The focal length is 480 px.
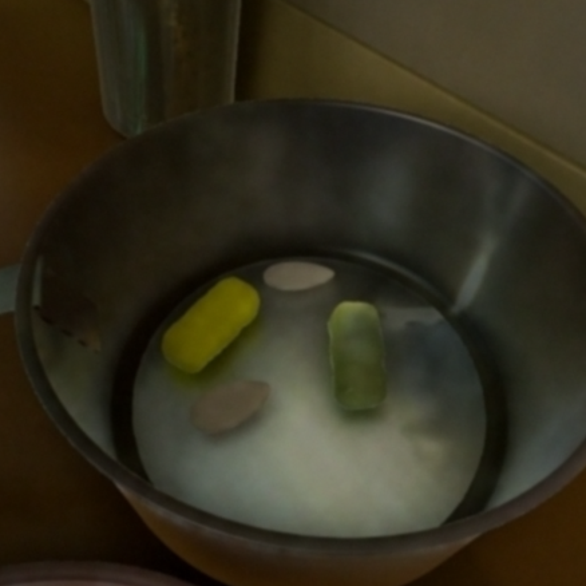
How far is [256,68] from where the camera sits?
0.523ft

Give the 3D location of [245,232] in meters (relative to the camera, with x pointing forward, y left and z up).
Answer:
(0.117, 0.012, 0.015)

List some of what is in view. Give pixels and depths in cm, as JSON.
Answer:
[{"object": "green jelly sweet", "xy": [355, 321], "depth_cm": 9.9}, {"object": "pumpkin seed", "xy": [303, 270], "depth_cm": 11.5}]

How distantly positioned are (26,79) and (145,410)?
14.1 centimetres

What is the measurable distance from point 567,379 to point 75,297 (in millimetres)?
75

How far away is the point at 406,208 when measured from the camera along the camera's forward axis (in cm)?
10.8

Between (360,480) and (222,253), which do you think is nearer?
(360,480)

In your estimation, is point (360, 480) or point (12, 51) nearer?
point (360, 480)

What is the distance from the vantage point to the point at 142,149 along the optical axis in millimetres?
86

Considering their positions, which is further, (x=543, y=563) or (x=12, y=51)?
(x=12, y=51)

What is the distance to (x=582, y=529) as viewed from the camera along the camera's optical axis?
93 millimetres

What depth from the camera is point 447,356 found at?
104 millimetres

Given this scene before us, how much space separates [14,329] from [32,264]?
0.046 meters

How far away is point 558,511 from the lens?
9.5cm

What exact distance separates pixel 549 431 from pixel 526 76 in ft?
0.254

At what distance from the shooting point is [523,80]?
105mm

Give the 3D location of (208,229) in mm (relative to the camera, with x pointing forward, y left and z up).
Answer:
(110, 19, 15)

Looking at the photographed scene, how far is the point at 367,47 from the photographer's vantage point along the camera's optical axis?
0.128 metres
